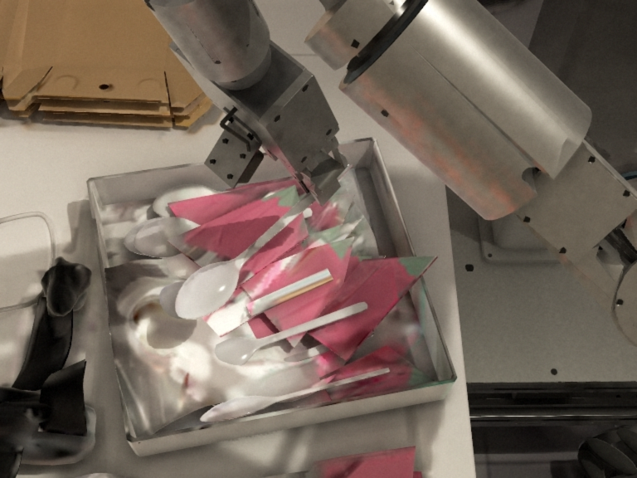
The thin cable near <23, 215> is how far from the pink napkin near <287, 317>? Tell me briefly. -> About 25.4 centimetres apart.
What's the depth of the white spoon near <207, 281> in this frame? Tell me briefly. -> It's roughly 73.8 centimetres from the lens.
How far is the thin cable near <23, 215> from where the picture was taken? Tell me briefly. -> I'd estimate 87.1 centimetres.
Give the depth of the narrow wrapped strip near <278, 299> relative to the camera. Tell me briefly. -> The narrow wrapped strip near <278, 299> sits about 80.8 centimetres away.
Distance of the pink napkin near <287, 317> from the lens? Tell me briefly. -> The pink napkin near <287, 317> sits about 80.5 centimetres away.
At what distance from the camera does pixel <357, 192> appear? Tell me briefly. -> Somewhere near 89.7 centimetres.
Let me know the depth of pixel <379, 297>. Tell me briefly. -> Close to 80.3 centimetres.
camera to pixel <191, 118> distance pls
Tell me briefly. -> Approximately 92.8 centimetres.
